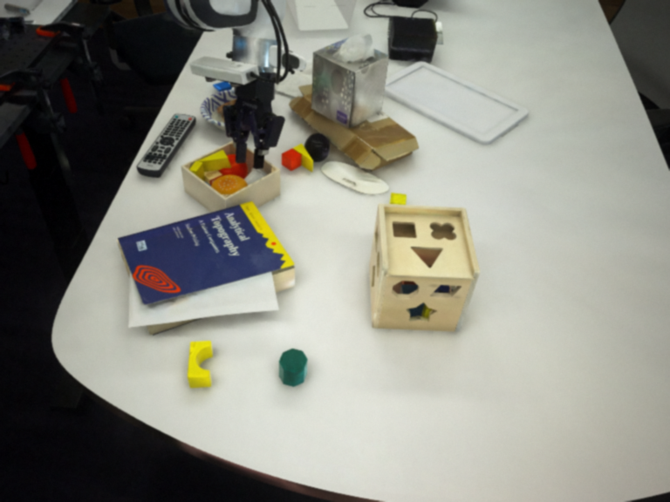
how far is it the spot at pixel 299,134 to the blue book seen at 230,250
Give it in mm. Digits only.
430
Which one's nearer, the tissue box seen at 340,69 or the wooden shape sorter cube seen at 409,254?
wooden shape sorter cube
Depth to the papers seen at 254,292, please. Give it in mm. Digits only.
888
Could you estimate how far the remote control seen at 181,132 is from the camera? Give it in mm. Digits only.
1228
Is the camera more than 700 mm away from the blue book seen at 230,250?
yes
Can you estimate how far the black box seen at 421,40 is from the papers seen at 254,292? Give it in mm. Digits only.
942
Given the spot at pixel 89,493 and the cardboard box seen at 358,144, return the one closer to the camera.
cardboard box seen at 358,144
